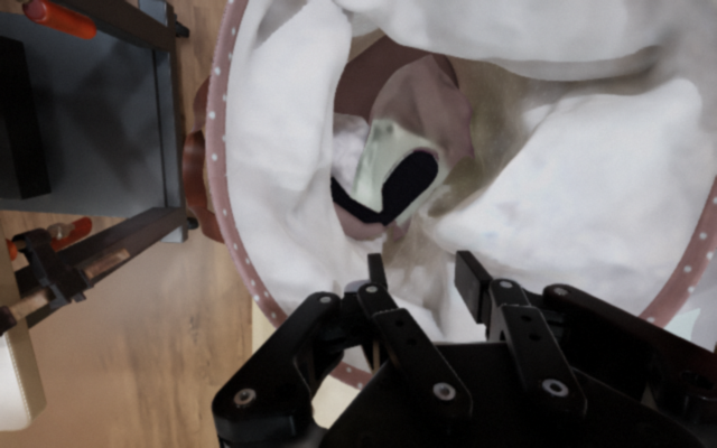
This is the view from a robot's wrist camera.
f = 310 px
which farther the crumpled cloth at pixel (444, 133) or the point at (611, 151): crumpled cloth at pixel (444, 133)
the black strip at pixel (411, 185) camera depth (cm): 52.4
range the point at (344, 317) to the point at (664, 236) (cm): 27.3
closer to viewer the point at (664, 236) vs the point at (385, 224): point at (664, 236)
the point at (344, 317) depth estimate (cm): 11.8
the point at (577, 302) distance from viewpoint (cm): 11.0
